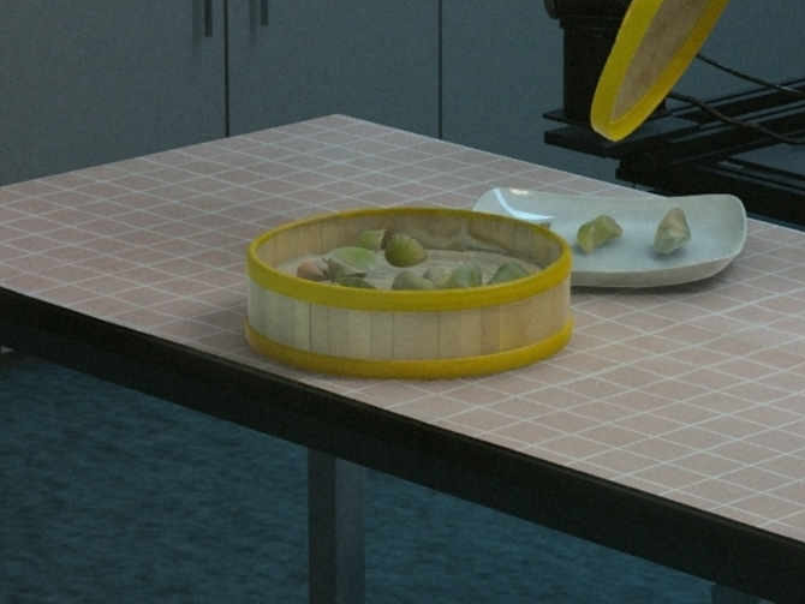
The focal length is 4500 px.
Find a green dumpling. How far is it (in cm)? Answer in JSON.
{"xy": [595, 234], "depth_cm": 377.1}
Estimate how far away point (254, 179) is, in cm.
402.4
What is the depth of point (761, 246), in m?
3.819
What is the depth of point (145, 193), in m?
3.972
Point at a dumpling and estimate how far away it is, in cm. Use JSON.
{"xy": [673, 225], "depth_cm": 377.3}
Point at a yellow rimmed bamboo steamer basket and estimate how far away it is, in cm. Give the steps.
Position in the image: (476, 314)
Endpoints: (247, 294), (569, 294)
Apparent size = 569 - 247 = 322 px
Physical size ~ 25.0 cm
Depth = focal length * physical size / apparent size = 4500 * 25.0 / 322 = 349.4 cm
